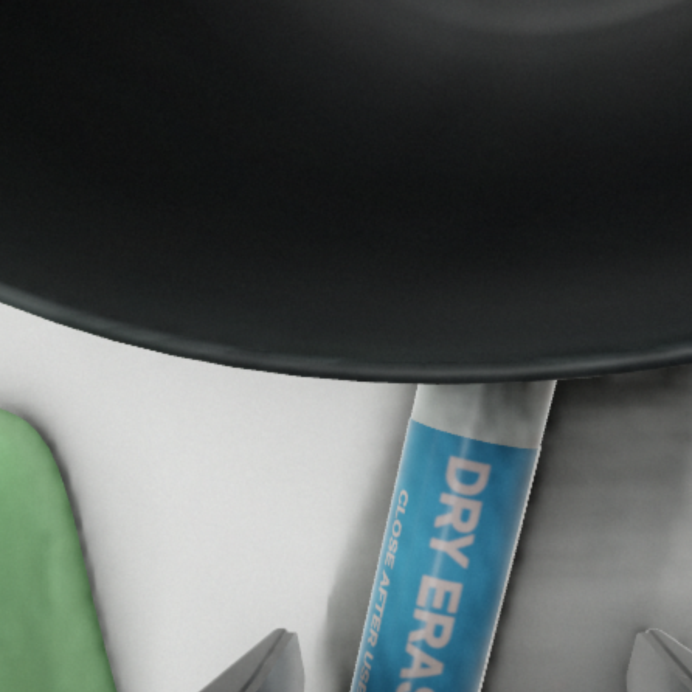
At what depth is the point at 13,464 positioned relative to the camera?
130 millimetres

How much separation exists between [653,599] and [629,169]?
56mm

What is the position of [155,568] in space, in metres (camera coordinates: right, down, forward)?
(-0.028, 0.034, 0.136)

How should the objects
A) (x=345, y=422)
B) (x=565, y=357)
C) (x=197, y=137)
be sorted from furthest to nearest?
1. (x=345, y=422)
2. (x=197, y=137)
3. (x=565, y=357)

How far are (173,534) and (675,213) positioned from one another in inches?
3.42

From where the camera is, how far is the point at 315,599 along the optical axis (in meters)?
0.13

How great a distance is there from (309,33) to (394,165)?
2.6 cm

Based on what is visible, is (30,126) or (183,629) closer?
(30,126)

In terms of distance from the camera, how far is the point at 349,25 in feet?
0.39

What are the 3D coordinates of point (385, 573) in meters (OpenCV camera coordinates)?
(0.005, 0.028, 0.108)

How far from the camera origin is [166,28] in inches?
4.53

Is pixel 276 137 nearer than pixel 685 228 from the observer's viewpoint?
No

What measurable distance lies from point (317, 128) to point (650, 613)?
7.5 centimetres

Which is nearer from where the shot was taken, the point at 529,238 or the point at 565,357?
the point at 565,357

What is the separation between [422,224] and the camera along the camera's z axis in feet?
0.31

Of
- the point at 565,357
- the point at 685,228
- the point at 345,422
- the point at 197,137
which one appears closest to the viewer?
the point at 565,357

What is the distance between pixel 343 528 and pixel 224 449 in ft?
0.07

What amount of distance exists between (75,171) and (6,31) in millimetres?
26

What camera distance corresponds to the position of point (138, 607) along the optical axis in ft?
0.45

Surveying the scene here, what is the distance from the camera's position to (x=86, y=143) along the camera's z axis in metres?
0.09

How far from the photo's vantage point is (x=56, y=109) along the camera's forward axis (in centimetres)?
9.6

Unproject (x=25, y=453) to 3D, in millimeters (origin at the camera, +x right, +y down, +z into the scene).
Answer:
(-46, 16, 133)

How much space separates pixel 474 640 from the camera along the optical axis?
0.10 metres
